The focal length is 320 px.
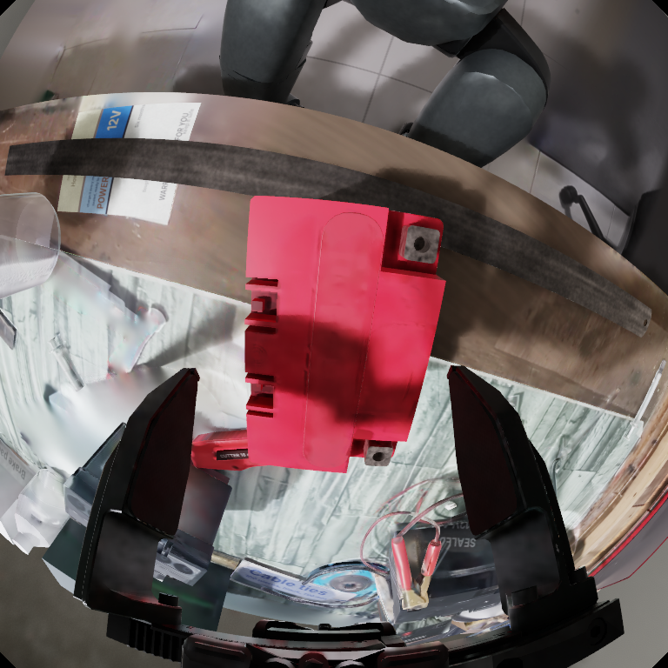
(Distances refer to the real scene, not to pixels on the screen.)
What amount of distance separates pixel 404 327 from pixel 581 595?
98mm

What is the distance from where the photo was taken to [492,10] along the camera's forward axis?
119mm

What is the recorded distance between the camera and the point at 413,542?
258mm

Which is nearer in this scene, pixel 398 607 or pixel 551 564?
pixel 551 564

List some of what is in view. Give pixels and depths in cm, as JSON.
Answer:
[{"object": "printed card", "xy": [118, 202], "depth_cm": 17.3}, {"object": "long dark strip", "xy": [147, 155], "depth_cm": 16.2}, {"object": "red battery", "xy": [277, 341], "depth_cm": 11.4}]

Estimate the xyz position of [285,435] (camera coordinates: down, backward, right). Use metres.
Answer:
(0.043, -0.129, -0.020)

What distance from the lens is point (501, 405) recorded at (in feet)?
0.239

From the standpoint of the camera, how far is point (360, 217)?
97 millimetres

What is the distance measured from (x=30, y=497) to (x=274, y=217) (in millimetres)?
430

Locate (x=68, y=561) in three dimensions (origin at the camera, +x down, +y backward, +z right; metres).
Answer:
(0.258, -0.202, -0.301)

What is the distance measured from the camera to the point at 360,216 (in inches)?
3.83

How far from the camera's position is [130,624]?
0.145 feet

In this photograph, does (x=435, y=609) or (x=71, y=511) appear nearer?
(x=71, y=511)

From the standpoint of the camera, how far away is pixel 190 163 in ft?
0.543

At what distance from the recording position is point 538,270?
0.608 ft

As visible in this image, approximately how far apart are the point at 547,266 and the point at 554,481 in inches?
6.88

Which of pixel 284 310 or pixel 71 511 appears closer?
pixel 284 310

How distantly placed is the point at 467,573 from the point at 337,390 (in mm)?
248
